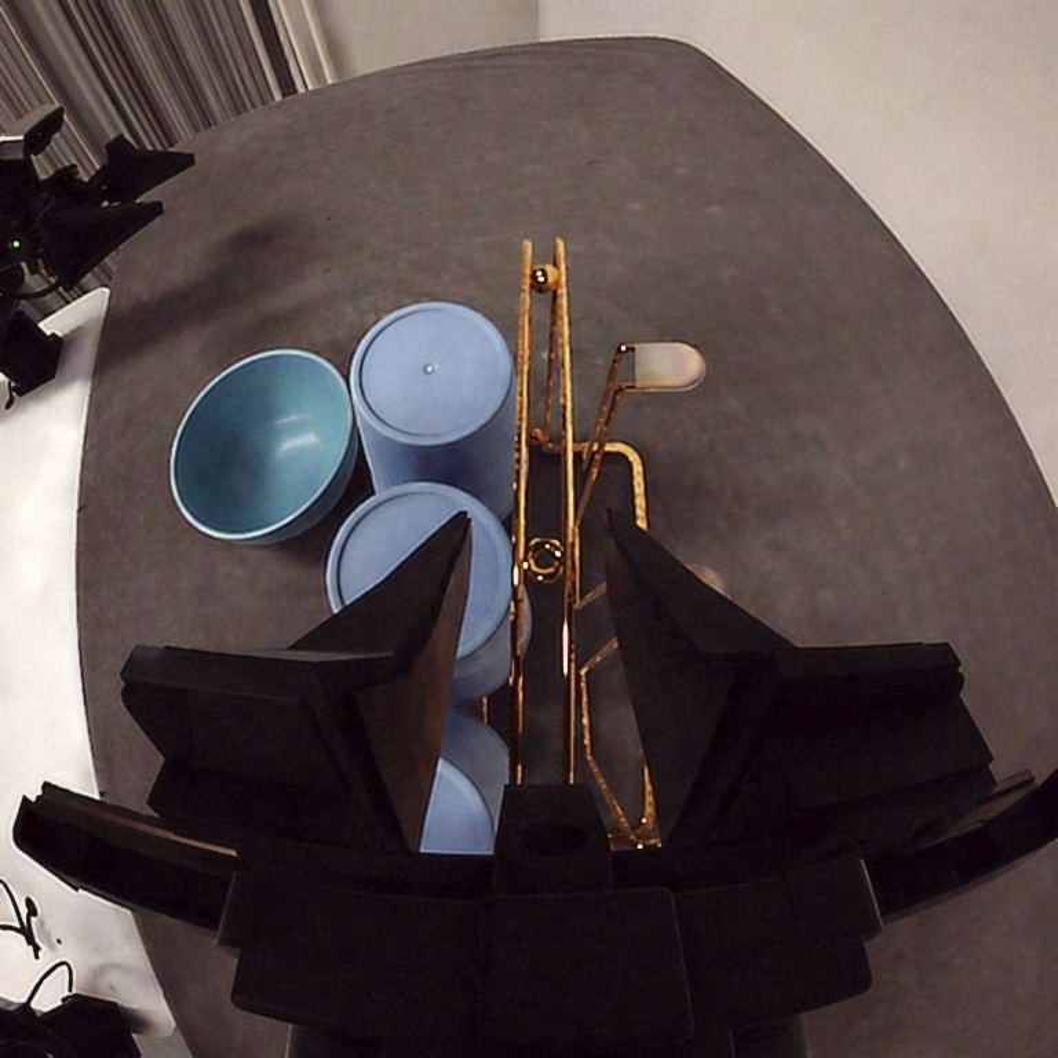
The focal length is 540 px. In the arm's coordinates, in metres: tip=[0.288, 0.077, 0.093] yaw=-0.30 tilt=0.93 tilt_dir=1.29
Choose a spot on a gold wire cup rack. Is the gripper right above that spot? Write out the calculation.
Gold wire cup rack: at (667, 358)
Going straight down, the gripper lands at: (541, 628)
Error right in the picture ≈ 0.046 m
Error up in the picture ≈ 0.074 m
Picture right, in the arm's axes = (cos(yaw), sin(yaw)) = (cos(-0.30), sin(-0.30)) = (0.955, -0.296)
Picture up, in the arm's axes = (-sin(yaw), cos(yaw)) = (0.296, 0.955)
Move = error right × picture right + error up × picture up = 0.046 × (0.955, -0.296) + 0.074 × (0.296, 0.955) = (0.066, 0.057) m
New position = tip + move = (0.288, 0.077) + (0.066, 0.057) = (0.354, 0.134) m
Distance to move = √(0.066² + 0.057²) = 0.087 m
Lined up (within 0.02 m)? 0.087 ≥ 0.02, so no
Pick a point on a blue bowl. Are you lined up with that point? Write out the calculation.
Blue bowl: at (278, 459)
Going straight down, the gripper lands at: (541, 628)
Error right in the picture ≈ -0.171 m
Error up in the picture ≈ 0.107 m
Picture right, in the arm's axes = (cos(yaw), sin(yaw)) = (cos(-0.30), sin(-0.30)) = (0.955, -0.296)
Picture up, in the arm's axes = (-sin(yaw), cos(yaw)) = (0.296, 0.955)
Move = error right × picture right + error up × picture up = -0.171 × (0.955, -0.296) + 0.107 × (0.296, 0.955) = (-0.132, 0.153) m
New position = tip + move = (0.288, 0.077) + (-0.132, 0.153) = (0.156, 0.230) m
Distance to move = √((-0.132)² + 0.153²) = 0.202 m
Lined up (within 0.02 m)? 0.202 ≥ 0.02, so no
